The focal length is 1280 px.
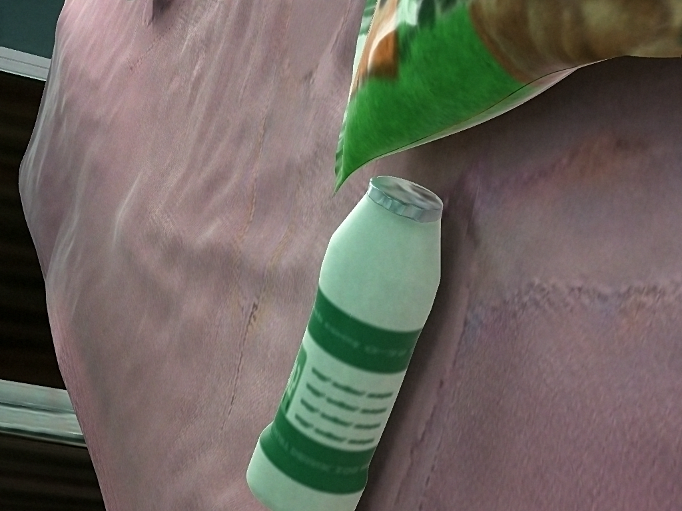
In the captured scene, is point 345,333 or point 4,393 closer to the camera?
point 345,333

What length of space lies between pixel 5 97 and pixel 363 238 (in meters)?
1.198

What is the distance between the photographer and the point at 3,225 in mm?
1457

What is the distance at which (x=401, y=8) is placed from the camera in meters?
0.361

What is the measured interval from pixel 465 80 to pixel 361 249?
0.204 feet

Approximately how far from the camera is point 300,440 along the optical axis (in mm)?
392

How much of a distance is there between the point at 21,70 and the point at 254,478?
1.178 m

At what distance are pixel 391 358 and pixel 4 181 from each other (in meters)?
1.165

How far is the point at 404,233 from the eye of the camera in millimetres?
372

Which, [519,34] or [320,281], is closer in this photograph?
[519,34]

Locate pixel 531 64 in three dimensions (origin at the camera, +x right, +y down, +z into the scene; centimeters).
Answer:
(4.7, -4.7, 31.4)

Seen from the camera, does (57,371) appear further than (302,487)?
Yes

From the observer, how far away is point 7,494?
795 millimetres

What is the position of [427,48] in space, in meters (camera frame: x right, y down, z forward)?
(0.023, -0.056, 0.345)

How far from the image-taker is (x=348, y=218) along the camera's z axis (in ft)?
1.256

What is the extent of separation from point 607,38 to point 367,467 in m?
0.174

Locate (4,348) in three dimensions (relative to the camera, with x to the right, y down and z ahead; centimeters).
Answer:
(-37.5, 10.3, 142.6)

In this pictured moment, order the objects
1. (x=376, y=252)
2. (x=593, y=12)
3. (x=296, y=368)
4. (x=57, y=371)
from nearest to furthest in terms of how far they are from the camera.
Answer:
(x=593, y=12) → (x=376, y=252) → (x=296, y=368) → (x=57, y=371)

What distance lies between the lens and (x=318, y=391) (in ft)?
1.267

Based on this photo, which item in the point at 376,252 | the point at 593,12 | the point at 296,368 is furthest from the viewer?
the point at 296,368

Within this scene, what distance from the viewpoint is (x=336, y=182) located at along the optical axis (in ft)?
1.454

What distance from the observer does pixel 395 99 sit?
0.373 m

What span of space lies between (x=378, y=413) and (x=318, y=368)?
23 mm
